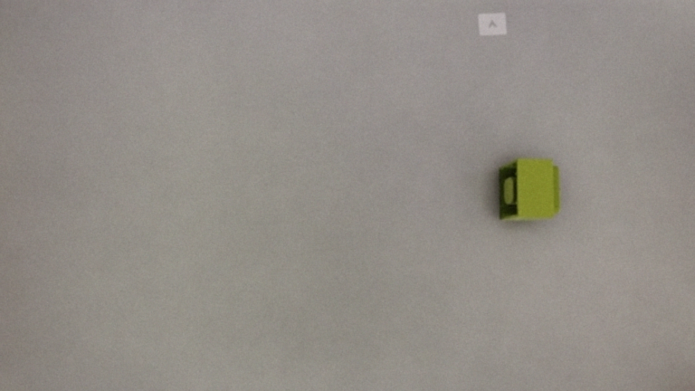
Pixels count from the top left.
What's the depth to the lime green toy brick seen at (x=521, y=180) (centimetres)? Answer in a sentence. The camera sees the lime green toy brick seen at (x=521, y=180) at a depth of 26.0cm.
For this image, determine the depth of the spot at (x=615, y=315). (Unit: centimetres) Answer in a sentence. From where the picture was taken, the spot at (x=615, y=315) is about 28.5cm away.
From where this photo was taken, how far away is the spot at (x=10, y=180) (centimetres)? Answer in a sentence. By my estimate, the spot at (x=10, y=180) is 29.3cm from the camera.
Report the point-to-point distance between the spot at (x=505, y=352) and the lime green toy brick seen at (x=521, y=180). (Unit: centimetres) Answer in a sentence. Measured point to point, the spot at (x=505, y=352) and the lime green toy brick seen at (x=521, y=180) are 10.2cm apart.
how far away is the spot at (x=505, y=352) from the camera in this shot
(Unit: centimetres) Answer in a sentence. The spot at (x=505, y=352) is at a depth of 28.3cm.
distance from camera to the spot at (x=386, y=160) (centimetres)? Answer in a sentence. Along the camera's viewing axis, the spot at (x=386, y=160) is 29.4cm out.
